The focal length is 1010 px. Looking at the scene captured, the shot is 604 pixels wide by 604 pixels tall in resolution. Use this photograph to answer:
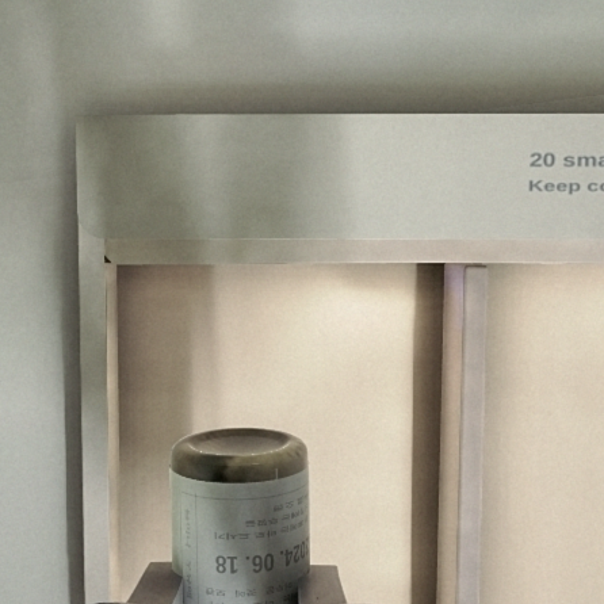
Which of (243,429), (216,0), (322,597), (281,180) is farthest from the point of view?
(216,0)

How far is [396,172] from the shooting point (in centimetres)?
22.4

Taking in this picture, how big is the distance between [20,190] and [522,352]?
132 mm

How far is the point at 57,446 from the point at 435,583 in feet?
0.337

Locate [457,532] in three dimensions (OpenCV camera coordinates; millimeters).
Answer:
(36, 53, 235)

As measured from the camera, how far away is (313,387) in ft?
0.838

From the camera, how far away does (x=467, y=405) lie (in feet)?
0.758

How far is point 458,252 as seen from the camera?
227mm

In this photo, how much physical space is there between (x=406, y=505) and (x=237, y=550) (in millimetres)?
103

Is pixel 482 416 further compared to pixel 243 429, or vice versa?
pixel 482 416

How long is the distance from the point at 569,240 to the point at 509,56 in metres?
0.053

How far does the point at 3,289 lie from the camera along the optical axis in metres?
0.254

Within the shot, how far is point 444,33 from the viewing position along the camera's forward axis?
250 mm

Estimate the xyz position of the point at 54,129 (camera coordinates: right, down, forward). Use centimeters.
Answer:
(-6.2, -4.3, 25.1)

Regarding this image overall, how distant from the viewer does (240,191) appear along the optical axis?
0.737 feet

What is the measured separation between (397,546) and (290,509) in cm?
10.1

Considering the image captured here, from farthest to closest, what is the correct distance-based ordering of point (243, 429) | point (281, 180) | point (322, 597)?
point (281, 180) > point (243, 429) > point (322, 597)

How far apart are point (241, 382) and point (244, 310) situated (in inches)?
0.72

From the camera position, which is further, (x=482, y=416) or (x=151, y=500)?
(x=151, y=500)

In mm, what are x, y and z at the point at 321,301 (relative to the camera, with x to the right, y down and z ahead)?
(5, 0, 253)

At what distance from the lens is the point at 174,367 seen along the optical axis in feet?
0.836

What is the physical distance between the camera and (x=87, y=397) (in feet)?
0.752

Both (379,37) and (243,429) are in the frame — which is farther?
(379,37)
